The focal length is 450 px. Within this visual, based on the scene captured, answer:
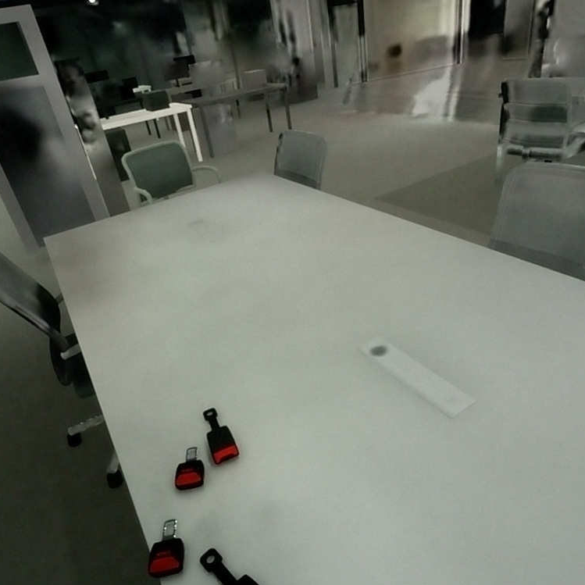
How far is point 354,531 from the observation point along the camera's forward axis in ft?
2.362

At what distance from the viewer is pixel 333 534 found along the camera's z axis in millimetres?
721

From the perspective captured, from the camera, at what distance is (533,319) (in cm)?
111.6

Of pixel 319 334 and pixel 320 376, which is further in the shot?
pixel 319 334

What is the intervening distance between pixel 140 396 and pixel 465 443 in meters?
0.722

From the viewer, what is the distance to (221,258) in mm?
1685

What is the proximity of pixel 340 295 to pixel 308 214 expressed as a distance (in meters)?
0.702

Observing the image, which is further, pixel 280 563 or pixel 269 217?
pixel 269 217

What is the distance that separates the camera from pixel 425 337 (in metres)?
1.117

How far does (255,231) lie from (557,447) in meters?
1.340

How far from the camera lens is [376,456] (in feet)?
2.743

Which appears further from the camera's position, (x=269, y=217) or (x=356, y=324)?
(x=269, y=217)

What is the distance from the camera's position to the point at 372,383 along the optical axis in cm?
100.1

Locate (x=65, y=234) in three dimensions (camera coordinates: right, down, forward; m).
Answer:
(-1.091, -0.278, 2.167)

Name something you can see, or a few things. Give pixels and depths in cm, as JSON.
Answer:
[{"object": "black seat belt buckle", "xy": [219, 438], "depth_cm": 88.4}, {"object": "black buckle extender", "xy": [192, 475], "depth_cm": 82.2}]

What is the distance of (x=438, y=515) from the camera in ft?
2.372

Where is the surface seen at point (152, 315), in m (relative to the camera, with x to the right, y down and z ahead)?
(-0.431, 0.072, 1.391)

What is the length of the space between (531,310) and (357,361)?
47.3 cm
